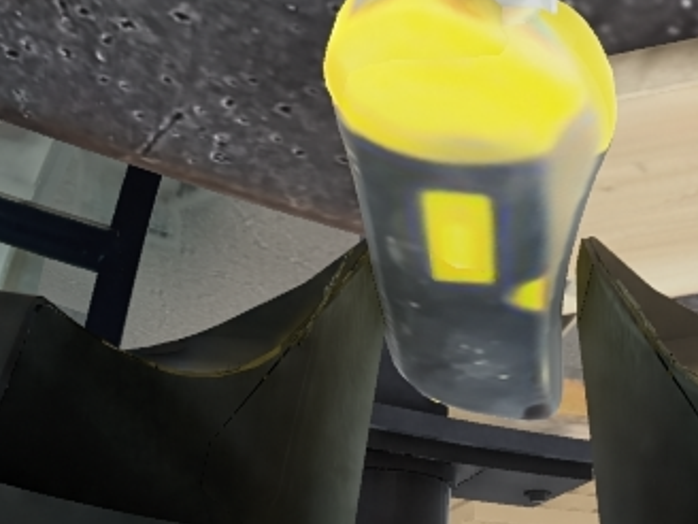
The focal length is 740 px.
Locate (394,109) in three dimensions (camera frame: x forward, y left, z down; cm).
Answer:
(9.3, -0.6, -1.9)

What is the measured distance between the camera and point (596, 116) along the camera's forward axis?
89mm

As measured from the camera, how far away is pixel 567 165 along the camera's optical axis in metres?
0.095

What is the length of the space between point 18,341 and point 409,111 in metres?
0.063

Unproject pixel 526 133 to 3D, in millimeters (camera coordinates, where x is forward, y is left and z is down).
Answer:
(91, -22, -16)

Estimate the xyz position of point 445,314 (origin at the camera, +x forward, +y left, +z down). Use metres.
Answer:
(0.136, -0.018, 0.010)

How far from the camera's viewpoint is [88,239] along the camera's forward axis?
112.9 cm

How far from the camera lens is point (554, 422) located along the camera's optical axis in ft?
4.735

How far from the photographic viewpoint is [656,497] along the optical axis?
0.082m

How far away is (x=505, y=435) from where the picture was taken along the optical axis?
38.7 centimetres

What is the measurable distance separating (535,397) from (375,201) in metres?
0.080

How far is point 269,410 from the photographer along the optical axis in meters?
0.083

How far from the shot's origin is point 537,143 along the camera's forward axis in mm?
92

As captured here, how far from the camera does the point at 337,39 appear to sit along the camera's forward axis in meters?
0.089

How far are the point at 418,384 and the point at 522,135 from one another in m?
0.090

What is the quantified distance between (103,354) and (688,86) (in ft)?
0.500

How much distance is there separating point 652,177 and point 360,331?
0.344 feet
